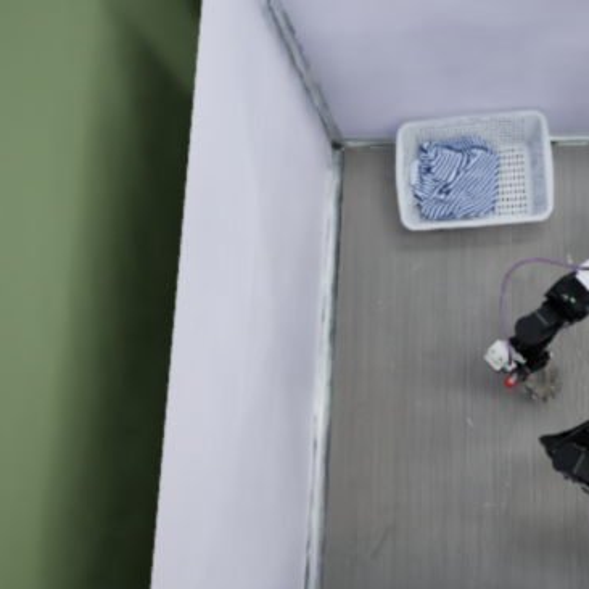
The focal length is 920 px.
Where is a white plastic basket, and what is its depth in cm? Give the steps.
Pixel: (527, 147)
Edge pixels: (396, 176), (551, 164)
Size in pixels = √((551 − 396)² + (176 − 164)²) = 155 px
True size ≈ 35.6 cm
Distance = focal length × true size / size in pixels = 920 × 35.6 / 155 = 211.3 cm
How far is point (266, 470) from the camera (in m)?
1.767
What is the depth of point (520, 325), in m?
1.756
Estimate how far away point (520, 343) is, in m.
1.835
